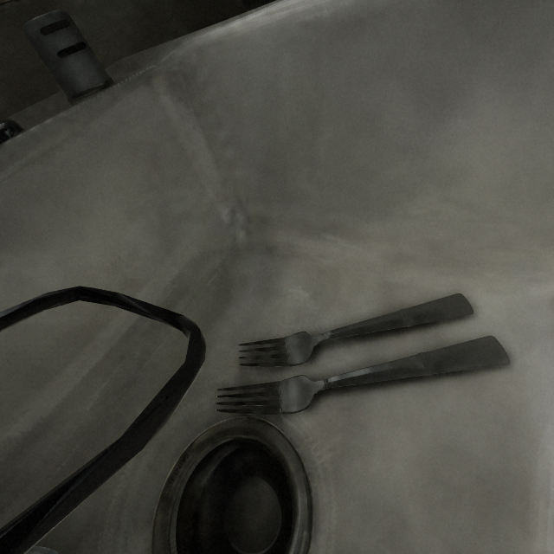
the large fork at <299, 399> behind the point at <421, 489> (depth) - 5.4 cm
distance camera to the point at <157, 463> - 22.3 cm
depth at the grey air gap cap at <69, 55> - 24.1 cm
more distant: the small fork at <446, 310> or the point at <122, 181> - The point at <122, 181>
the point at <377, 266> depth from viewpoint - 27.0 cm
